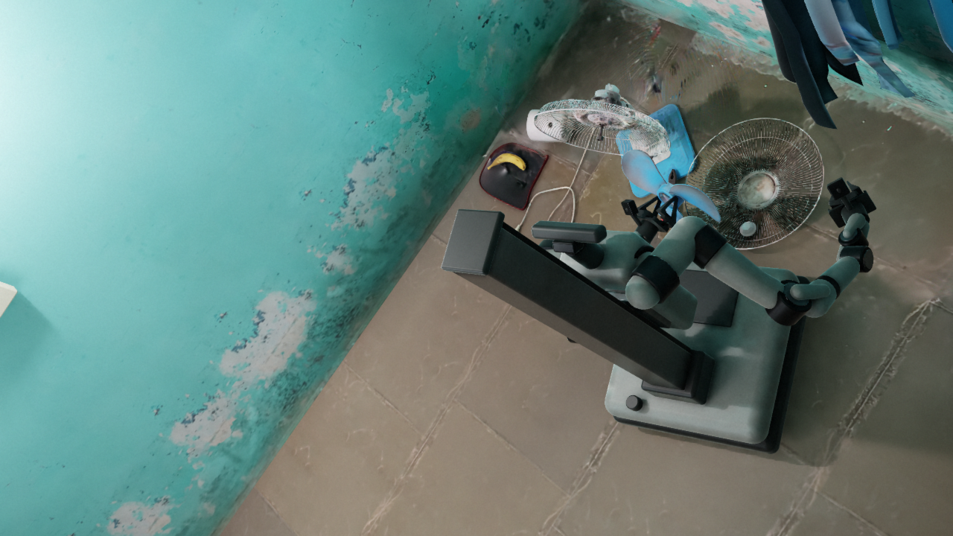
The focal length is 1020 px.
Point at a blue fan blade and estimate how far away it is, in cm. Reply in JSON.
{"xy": [647, 175], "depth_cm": 297.1}
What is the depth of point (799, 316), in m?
2.261
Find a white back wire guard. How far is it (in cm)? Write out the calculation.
Position in the image: (581, 115)
Endpoints: (536, 113), (669, 140)
Size in pixels = sqrt((669 - 536)^2 + (140 - 113)^2) = 136 px
Real size ≈ 40.6 cm
Depth = focal length * real size / size in pixels = 1020 * 40.6 / 136 = 304.5 cm
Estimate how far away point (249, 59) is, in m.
2.945
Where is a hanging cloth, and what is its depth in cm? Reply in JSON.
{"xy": [848, 31], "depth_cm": 216.5}
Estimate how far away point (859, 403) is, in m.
2.671
